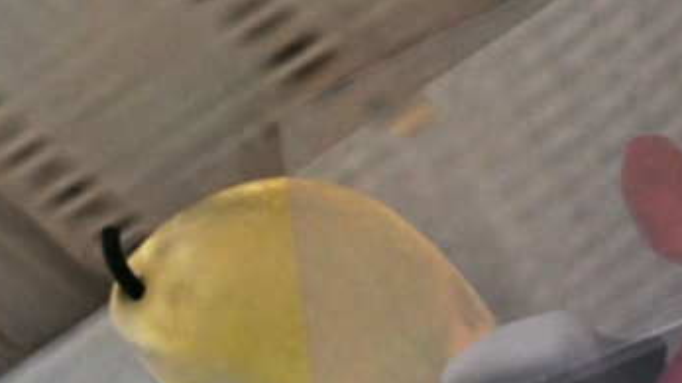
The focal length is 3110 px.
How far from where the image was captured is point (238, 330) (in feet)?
1.984

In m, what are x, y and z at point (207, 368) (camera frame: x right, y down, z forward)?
(-0.026, 0.035, 0.607)

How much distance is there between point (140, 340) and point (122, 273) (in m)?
0.015

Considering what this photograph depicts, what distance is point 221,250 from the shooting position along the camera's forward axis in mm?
609

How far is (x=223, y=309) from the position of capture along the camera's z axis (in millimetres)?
604

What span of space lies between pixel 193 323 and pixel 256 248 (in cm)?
2.0

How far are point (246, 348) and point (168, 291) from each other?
0.062 feet

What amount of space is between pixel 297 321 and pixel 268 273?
1.1cm

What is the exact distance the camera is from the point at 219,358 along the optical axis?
1.987 feet

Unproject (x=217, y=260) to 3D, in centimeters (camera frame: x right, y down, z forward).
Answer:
(-2.4, 1.3, 60.8)

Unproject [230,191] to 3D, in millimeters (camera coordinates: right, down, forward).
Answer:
(-22, 0, 627)

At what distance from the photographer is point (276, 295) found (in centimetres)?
60.7

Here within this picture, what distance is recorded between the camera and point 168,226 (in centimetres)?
61.9

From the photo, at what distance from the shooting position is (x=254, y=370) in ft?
1.993

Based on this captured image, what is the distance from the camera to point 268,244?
611mm

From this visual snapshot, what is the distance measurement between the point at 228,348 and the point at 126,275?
0.025 meters

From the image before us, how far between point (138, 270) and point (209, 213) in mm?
19

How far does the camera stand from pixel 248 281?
60.6 centimetres
